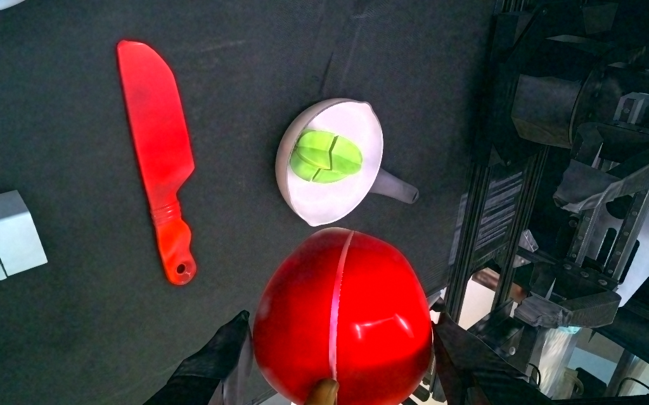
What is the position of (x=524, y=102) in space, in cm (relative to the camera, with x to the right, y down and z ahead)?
(24.1, -12.0, 55.5)

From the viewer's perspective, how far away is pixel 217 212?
0.397 metres

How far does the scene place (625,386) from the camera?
1107mm

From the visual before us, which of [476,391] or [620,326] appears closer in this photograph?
[476,391]

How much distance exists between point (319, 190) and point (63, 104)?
241 mm

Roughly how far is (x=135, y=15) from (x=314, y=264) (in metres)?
0.249

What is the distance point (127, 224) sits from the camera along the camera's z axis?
347 millimetres

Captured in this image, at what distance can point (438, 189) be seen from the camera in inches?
24.27

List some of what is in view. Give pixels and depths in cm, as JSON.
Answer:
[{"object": "red toy knife", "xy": [160, 133], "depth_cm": 33.2}, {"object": "red toy fruit", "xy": [393, 339], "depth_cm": 11.7}, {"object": "green toy star fruit", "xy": [315, 148], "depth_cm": 39.9}]

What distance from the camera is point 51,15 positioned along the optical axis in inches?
10.50

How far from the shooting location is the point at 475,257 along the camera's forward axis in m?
0.778

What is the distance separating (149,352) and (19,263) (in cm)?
16.8

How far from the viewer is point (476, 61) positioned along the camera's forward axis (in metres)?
0.559

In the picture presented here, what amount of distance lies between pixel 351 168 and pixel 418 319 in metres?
0.305

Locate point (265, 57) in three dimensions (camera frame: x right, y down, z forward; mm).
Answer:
(-47, -116, 369)

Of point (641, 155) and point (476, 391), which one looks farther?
point (641, 155)

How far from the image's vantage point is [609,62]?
20.34 inches

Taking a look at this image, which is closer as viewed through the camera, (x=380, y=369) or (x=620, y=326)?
(x=380, y=369)
